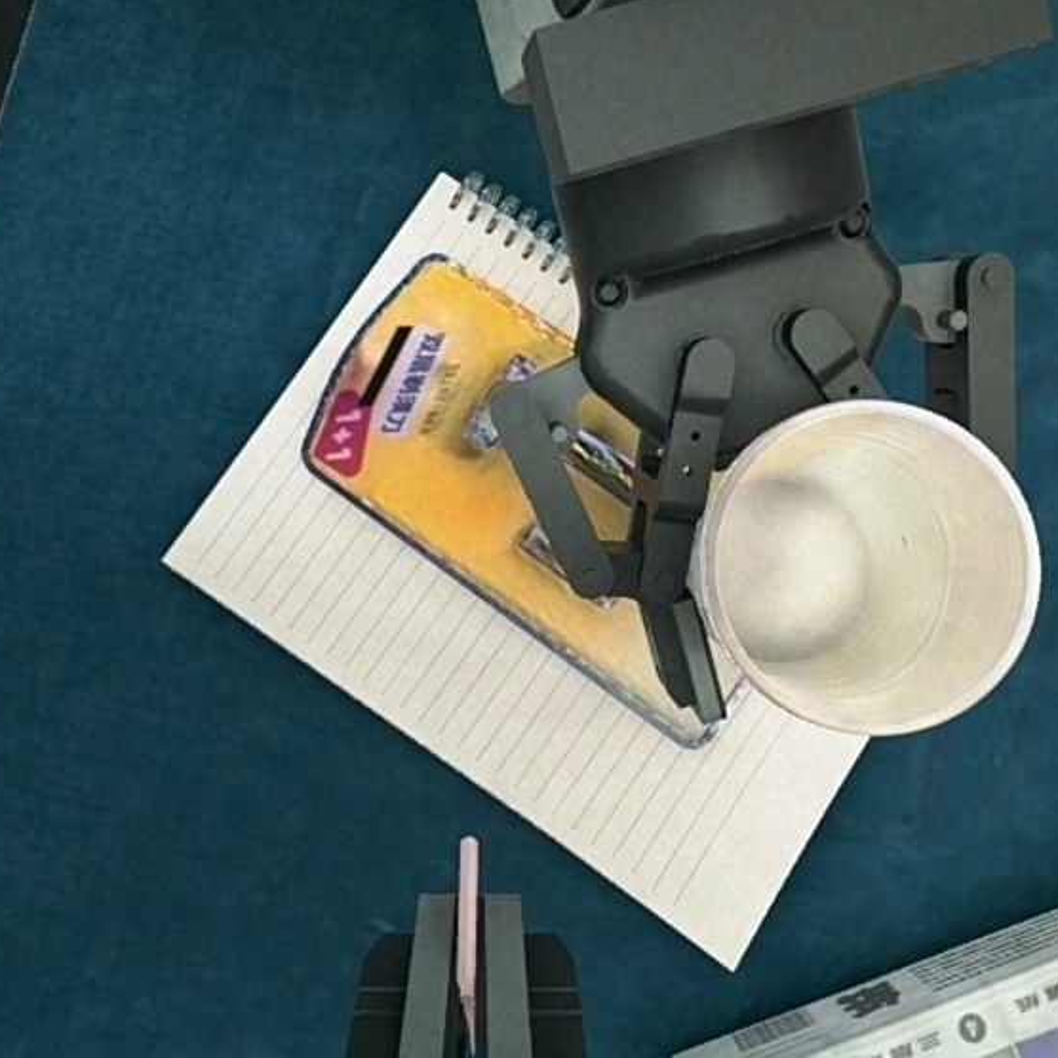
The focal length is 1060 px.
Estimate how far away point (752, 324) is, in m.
0.263
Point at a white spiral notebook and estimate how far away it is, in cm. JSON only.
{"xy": [335, 594], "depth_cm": 38.6}
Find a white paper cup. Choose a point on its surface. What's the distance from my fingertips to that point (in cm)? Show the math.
Where the fingertips would meet: at (470, 980), depth ≈ 14.9 cm
White paper cup: at (885, 615), depth ≈ 28.4 cm
Ahead = object depth - fingertip depth = 28.4 - 14.9 = 13.5 cm
Right of the fingertips ≈ 10.9 cm
Down from the fingertips ≈ -3.8 cm
Distance = √(ahead² + right² + down²) = √(13.5² + 10.9² + (-3.8)²) = 17.8 cm
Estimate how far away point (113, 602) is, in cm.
39.6
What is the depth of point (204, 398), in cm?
40.3
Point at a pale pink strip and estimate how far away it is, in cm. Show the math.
Location: (467, 998)
Edge pixels: (465, 1014), (468, 837)
Span in the image = √((468 - 465)² + (1014 - 837)²) = 177 px
True span ≈ 2.3 cm
Depth = focal length · true span / span in the image = 1060 · 2.3 / 177 = 13.8 cm
